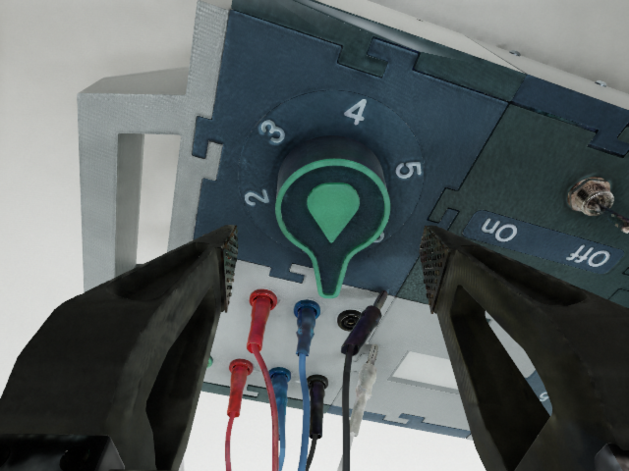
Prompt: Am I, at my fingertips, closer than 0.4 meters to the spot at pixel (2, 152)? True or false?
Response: true

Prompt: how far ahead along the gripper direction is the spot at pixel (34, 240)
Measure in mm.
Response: 116 millimeters

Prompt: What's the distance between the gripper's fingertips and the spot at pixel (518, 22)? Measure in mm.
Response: 156 millimeters

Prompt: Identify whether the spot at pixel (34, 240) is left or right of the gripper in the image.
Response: left

